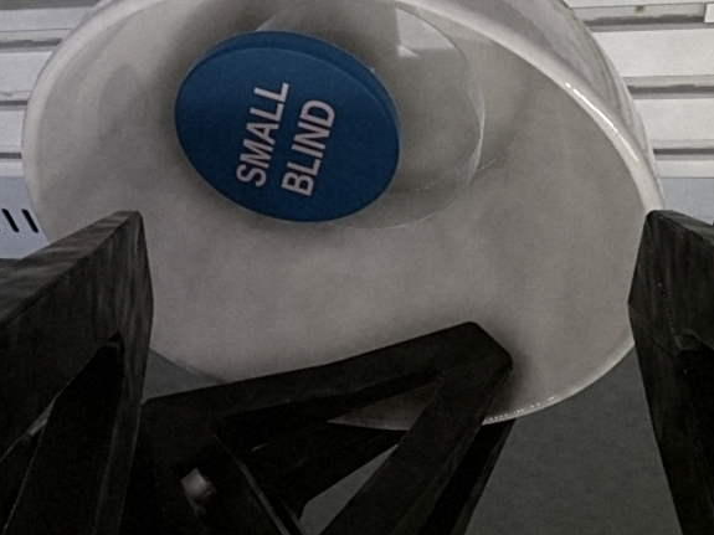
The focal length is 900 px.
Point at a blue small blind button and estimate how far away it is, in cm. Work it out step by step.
Location: (330, 158)
Endpoints: (186, 74), (392, 177)
Size in pixels = sqrt((392 - 186)**2 + (177 - 74)**2) = 230 px
True size ~ 4.8 cm
Depth = focal length * true size / size in pixels = 900 * 4.8 / 230 = 18.8 cm
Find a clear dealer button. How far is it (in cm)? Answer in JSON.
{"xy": [445, 78], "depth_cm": 18.0}
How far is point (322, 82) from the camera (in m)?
0.179
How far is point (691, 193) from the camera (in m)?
0.360
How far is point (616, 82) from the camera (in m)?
0.141
